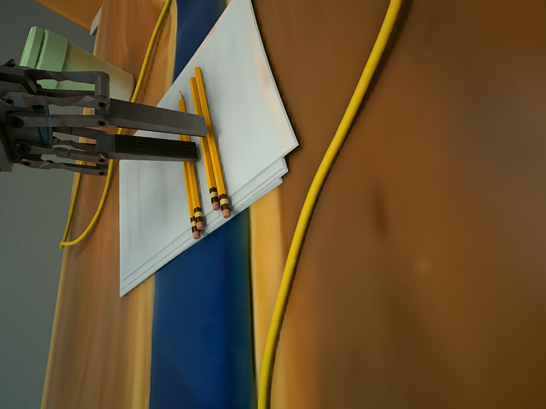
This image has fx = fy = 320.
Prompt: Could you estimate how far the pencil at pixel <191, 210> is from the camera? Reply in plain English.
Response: 296 mm or so.

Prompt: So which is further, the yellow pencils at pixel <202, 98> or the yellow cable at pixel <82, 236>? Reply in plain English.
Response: The yellow cable is the farther one.

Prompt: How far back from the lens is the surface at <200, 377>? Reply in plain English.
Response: Its depth is about 263 mm.

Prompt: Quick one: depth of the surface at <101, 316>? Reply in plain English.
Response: I'd estimate 439 mm.

